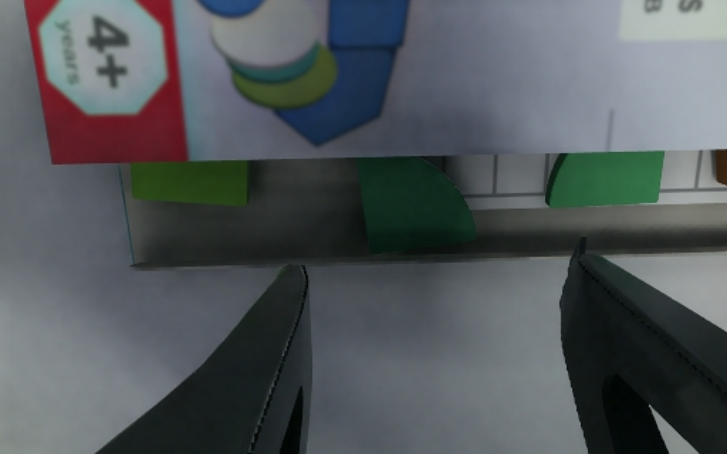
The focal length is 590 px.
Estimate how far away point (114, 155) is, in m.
0.107
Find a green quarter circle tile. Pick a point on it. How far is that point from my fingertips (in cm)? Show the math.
Where the fingertips would meet: pixel (437, 288), depth ~ 9.6 cm
Green quarter circle tile: pixel (391, 186), depth ~ 13.2 cm
Ahead = object depth - fingertip depth = 13.2 - 9.6 = 3.6 cm
Right of the fingertips ~ -0.6 cm
Down from the fingertips ~ -1.9 cm
Straight-line distance = sqrt(ahead**2 + right**2 + down**2) = sqrt(3.6**2 + (-0.6)**2 + (-1.9)**2) = 4.1 cm
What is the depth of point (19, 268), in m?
0.146
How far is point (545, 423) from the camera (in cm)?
16.4
